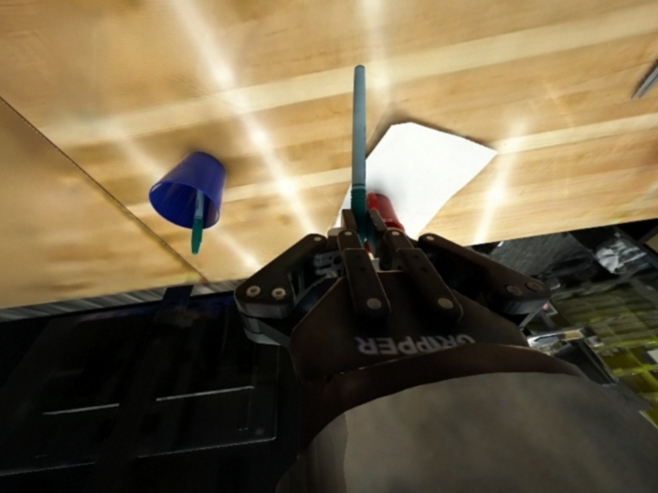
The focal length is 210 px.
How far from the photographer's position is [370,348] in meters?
0.066

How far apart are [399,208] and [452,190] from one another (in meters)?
0.101

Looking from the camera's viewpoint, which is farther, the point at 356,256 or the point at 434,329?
the point at 356,256

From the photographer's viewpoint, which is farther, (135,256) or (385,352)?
(135,256)

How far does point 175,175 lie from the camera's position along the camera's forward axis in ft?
0.863

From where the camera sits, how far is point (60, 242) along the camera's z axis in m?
0.434

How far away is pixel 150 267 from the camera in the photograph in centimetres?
52.2

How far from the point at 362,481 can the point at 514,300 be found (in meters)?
0.086

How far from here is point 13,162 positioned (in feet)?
1.019

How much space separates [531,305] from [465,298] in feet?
0.081

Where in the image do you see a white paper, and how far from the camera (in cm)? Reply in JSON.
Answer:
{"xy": [398, 164], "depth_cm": 36.2}

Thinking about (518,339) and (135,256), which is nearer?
(518,339)

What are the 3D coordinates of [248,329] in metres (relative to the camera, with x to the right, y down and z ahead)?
(-0.034, 0.035, 0.088)

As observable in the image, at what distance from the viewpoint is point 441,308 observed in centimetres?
7.2

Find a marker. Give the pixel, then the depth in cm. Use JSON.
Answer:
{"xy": [361, 131], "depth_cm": 15.9}

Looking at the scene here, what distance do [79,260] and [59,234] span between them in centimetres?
9.2

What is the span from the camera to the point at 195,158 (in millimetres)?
304

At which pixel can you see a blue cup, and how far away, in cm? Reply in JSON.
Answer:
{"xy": [176, 192], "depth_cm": 31.9}

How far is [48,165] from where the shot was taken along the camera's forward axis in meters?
0.319

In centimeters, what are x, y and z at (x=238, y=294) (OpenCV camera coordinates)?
(-3.4, 1.9, 8.1)
